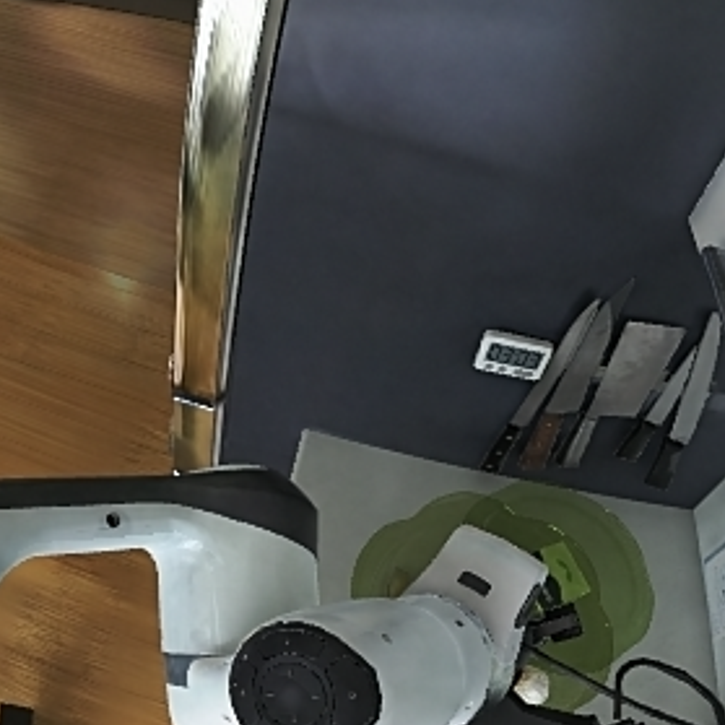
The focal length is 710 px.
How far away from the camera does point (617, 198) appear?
65.6cm

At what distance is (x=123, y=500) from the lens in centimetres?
35.1

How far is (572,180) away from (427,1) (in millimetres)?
228

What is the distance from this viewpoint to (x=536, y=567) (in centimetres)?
40.8

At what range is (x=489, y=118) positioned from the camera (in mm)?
617

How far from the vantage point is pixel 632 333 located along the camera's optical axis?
0.777 m

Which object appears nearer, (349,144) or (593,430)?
(349,144)

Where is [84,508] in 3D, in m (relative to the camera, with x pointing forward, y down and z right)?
(0.335, 0.076, -0.139)

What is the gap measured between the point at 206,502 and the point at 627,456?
715mm

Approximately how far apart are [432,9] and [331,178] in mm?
208

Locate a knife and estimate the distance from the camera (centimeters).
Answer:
(580, 328), 78.3 centimeters

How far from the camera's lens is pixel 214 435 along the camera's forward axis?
1.137 m

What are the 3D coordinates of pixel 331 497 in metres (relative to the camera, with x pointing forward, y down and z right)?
(0.954, 0.184, -0.044)

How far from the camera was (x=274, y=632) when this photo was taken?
307 millimetres

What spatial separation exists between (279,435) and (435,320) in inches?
13.49

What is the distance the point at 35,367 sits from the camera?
6.646ft
